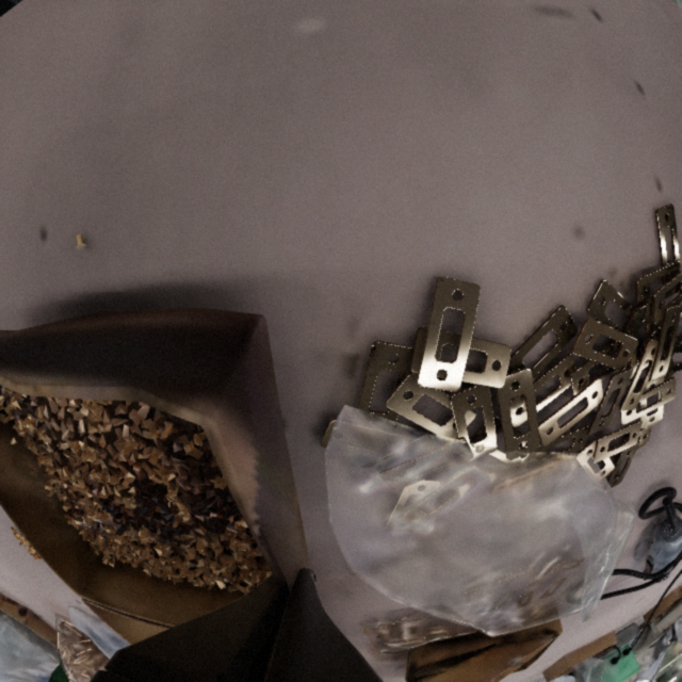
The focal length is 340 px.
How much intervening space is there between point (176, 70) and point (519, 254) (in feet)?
0.443

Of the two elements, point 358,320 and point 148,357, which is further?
point 358,320

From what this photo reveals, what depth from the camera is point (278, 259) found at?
0.348ft

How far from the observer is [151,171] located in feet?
0.305

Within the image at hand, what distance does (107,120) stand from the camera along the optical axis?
8.4 centimetres

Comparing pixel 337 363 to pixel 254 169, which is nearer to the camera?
pixel 254 169

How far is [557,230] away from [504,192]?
2.7 centimetres

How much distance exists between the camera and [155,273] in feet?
0.347

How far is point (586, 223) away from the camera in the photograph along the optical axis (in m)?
0.103

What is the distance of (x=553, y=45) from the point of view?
0.252 feet

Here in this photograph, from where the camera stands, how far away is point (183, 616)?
10.1 centimetres

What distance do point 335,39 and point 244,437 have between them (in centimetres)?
11.7

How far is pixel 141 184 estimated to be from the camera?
0.094 metres

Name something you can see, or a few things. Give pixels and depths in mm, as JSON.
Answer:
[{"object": "metal plate", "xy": [550, 325], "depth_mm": 115}]

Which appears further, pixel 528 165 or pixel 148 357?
pixel 528 165

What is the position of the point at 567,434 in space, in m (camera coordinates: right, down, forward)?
(0.106, 0.044, 0.132)

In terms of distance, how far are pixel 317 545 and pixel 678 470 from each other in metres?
0.283

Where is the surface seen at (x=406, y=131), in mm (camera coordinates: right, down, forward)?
(21, -66, 92)
